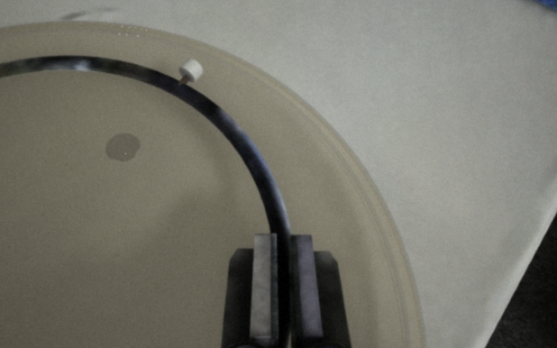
Which sits in front relative to the camera, the spot at pixel column 322, row 79 or the black ring at column 65, row 63? the black ring at column 65, row 63
Tell me how far into the scene the spot at pixel column 185, row 98 sits, measured from the camera. 0.181 m
Say which is nearer to the lens: the spot at pixel column 409, row 11 or the spot at pixel column 464, row 247. the spot at pixel column 464, row 247
Depth order question: does the spot at pixel column 216, row 27 come after the spot at pixel column 488, row 343 going away from the camera? no
